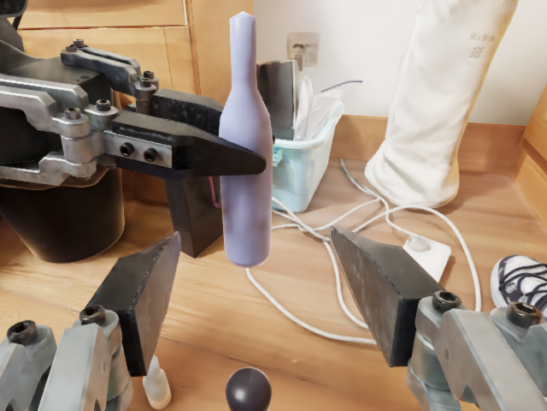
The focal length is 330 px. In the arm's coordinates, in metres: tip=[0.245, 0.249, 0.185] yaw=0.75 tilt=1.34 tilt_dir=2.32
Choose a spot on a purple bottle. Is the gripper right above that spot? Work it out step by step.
Purple bottle: pixel (239, 212)
Where the gripper would land: (256, 390)
Gap right in the image ≈ -0.007 m
Gap up in the image ≈ 0.012 m
Image right, in the arm's axes = (cos(yaw), sin(yaw)) = (cos(0.75), sin(0.75)) = (0.732, 0.682)
Image up, in the arm's axes = (-sin(yaw), cos(yaw)) = (-0.682, 0.732)
Move = gap right * image right + gap up * image up = -0.007 * (0.732, 0.682) + 0.012 * (-0.682, 0.732) = (-0.013, 0.004) m
New position = tip + move = (0.245, 0.249) + (-0.013, 0.004) = (0.232, 0.253) m
Length of the move = sqrt((-0.013)^2 + 0.004^2) = 0.014 m
Lined up (within 0.02 m)? 0.014 < 0.02, so yes
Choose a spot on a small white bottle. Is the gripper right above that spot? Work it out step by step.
Small white bottle: pixel (156, 381)
Where the gripper would land: (256, 390)
Gap right in the image ≈ -0.113 m
Gap up in the image ≈ 0.101 m
Image right, in the arm's axes = (cos(yaw), sin(yaw)) = (cos(0.75), sin(0.75)) = (0.732, 0.682)
Image up, in the arm's axes = (-sin(yaw), cos(yaw)) = (-0.682, 0.732)
Move = gap right * image right + gap up * image up = -0.113 * (0.732, 0.682) + 0.101 * (-0.682, 0.732) = (-0.152, -0.003) m
New position = tip + move = (0.245, 0.249) + (-0.152, -0.003) = (0.093, 0.246) m
Length of the move = sqrt((-0.152)^2 + (-0.003)^2) = 0.152 m
Lined up (within 0.02 m)? 0.152 >= 0.02, so no
